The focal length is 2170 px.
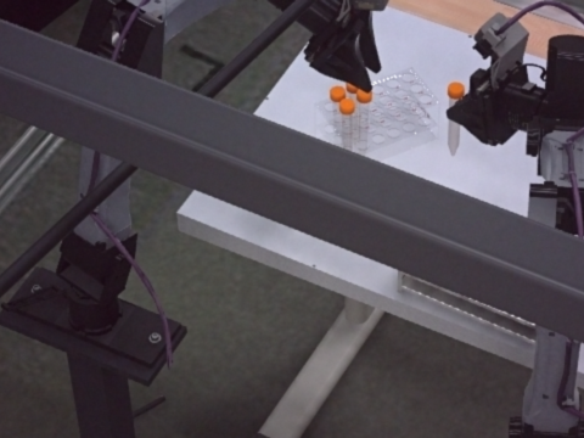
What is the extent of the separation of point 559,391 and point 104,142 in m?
1.068

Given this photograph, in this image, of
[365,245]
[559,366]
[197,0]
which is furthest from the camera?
[197,0]

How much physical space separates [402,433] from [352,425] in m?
0.082

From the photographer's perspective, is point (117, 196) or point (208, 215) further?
point (208, 215)

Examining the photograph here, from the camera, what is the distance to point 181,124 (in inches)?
55.25

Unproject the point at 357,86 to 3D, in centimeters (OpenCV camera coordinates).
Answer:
(8.3, -16.8, 276.3)

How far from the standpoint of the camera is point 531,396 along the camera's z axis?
7.973 ft

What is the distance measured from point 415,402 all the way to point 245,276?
39.4 cm

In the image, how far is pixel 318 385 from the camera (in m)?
3.500

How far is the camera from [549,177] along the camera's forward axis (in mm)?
2388

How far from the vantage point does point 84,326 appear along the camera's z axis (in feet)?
8.974

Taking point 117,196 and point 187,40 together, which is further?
point 187,40

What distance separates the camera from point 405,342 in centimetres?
360.6

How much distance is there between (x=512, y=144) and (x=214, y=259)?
902mm

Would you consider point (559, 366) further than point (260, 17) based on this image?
No

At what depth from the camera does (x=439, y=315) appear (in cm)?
276.8

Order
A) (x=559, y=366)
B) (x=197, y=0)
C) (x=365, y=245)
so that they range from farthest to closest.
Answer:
1. (x=197, y=0)
2. (x=559, y=366)
3. (x=365, y=245)

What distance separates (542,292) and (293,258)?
152.7 centimetres

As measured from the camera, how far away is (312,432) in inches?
137.07

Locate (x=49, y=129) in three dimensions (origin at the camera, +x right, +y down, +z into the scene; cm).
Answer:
(-16.3, -6.0, 145.8)

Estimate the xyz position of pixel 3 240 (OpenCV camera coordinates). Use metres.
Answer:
(-0.502, 0.037, 3.780)

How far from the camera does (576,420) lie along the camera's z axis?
2.440m

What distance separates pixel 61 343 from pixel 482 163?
630 mm
